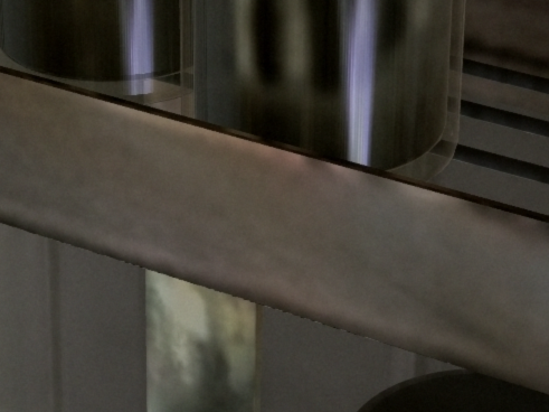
**If you measured straight from pixel <98, 382> to pixel <15, 130> with a ruler, what would you get? Use a full sentence.**
The distance separating pixel <98, 382> and pixel <15, 130> is roughly 13.8 cm.

**Pixel <12, 137> and pixel <378, 376>: which one is nearer to the camera? Use a full sentence.**
Of pixel <12, 137> and pixel <378, 376>, the shallower in depth is pixel <12, 137>.

**Find the depth of pixel <266, 298>. Use a full sentence.**
From the lens, pixel <266, 298> is about 29.4 cm away.

**How far does the camera sit from pixel <476, 118>? Use a full sentence.**
The distance between the lens and pixel <476, 118> is 33.4 cm.

**What is the direct line distance between pixel <12, 137> and pixel <378, 376>? Use a full sentence.**
The 3D distance between pixel <12, 137> and pixel <378, 376> comes to 11.4 cm.

**depth from camera for pixel <77, 395>
Use a full sentence.**
The camera sees pixel <77, 395> at a depth of 44.0 cm.

**What is the Euclidean distance between pixel <266, 298> and pixel <77, 395>? Use a full sentence.**
From pixel <266, 298> to pixel <77, 395> it is 15.4 cm.

